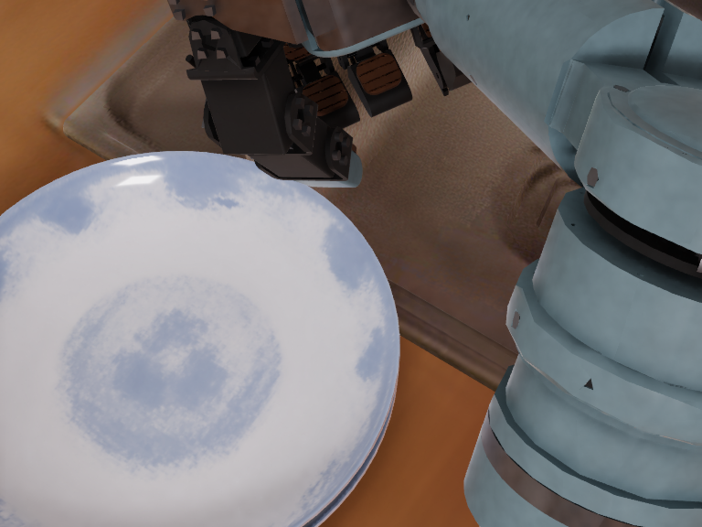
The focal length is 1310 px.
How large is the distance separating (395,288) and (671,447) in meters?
0.35

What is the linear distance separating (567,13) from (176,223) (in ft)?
1.09

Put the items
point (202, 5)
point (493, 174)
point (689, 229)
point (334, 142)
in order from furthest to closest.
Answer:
point (493, 174) → point (334, 142) → point (202, 5) → point (689, 229)

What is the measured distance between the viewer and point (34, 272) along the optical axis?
23.76 inches

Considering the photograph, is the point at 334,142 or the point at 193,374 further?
the point at 193,374

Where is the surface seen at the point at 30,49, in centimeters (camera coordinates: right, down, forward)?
(-17.4, -11.6, 71.1)

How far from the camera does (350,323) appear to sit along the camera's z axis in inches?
22.95

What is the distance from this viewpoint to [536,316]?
0.29 metres

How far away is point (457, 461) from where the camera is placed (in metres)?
0.57

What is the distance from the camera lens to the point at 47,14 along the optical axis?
0.72 m

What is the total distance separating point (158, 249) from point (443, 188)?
11.95 inches

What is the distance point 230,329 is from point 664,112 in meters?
0.35

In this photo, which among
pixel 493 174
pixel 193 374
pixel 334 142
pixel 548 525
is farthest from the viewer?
pixel 493 174

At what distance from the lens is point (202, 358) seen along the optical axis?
586 millimetres

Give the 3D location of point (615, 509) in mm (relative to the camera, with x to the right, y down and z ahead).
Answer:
(57, 53, 285)

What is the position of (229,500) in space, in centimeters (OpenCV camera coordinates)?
(-5.0, 9.9, 54.7)

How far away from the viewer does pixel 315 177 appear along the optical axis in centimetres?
49.6

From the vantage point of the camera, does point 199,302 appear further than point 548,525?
Yes

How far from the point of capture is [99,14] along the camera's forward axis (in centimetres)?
72.4

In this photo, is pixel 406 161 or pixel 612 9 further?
pixel 406 161

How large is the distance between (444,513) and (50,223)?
0.22 meters

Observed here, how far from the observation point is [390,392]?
1.787 feet

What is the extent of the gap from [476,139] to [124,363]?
38.4cm
